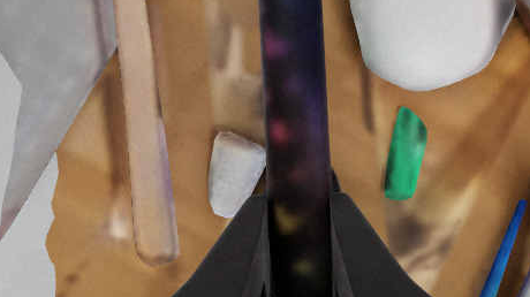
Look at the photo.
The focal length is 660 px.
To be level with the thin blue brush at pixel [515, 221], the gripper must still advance 3 in.
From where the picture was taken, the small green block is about 8 in away.
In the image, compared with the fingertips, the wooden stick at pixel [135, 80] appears higher.
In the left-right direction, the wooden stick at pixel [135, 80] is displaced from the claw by 2 in to the left.
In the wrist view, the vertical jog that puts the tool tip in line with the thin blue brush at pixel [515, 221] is 3 in down.
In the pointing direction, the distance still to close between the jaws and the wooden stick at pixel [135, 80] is 3 in.
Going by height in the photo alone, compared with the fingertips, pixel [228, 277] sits lower.
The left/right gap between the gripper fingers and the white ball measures 2 in to the right.
